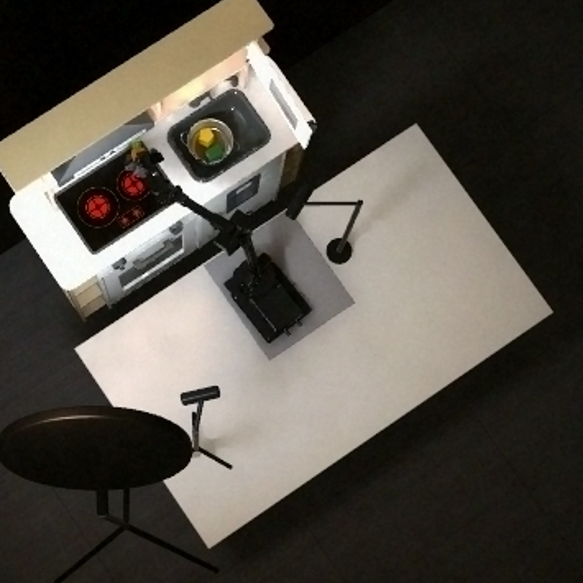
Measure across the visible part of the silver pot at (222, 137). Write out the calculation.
Physical size: about 12.3 cm
Opposite edges: (192, 154), (229, 128)
Size in pixels = sqrt((229 - 192)^2 + (154 - 128)^2) = 45 px
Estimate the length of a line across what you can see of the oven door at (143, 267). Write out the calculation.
Physical size: about 30.0 cm
Opposite edges: (107, 291), (195, 233)
Size in pixels = sqrt((195 - 107)^2 + (291 - 233)^2) = 105 px
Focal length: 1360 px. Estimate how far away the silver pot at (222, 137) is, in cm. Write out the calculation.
Distance from the camera = focal length * physical size / size in pixels = 1360 * 12.3 / 45 = 371.7 cm
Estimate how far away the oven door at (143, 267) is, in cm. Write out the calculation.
Distance from the camera = focal length * physical size / size in pixels = 1360 * 30.0 / 105 = 388.6 cm
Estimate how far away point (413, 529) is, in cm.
397.7
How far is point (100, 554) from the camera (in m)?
3.945
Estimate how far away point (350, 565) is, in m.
3.957
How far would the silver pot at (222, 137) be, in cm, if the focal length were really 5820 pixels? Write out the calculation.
Distance from the camera = focal length * physical size / size in pixels = 5820 * 12.3 / 45 = 1590.8 cm
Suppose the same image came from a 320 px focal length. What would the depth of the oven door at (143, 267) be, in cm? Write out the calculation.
Distance from the camera = focal length * physical size / size in pixels = 320 * 30.0 / 105 = 91.4 cm
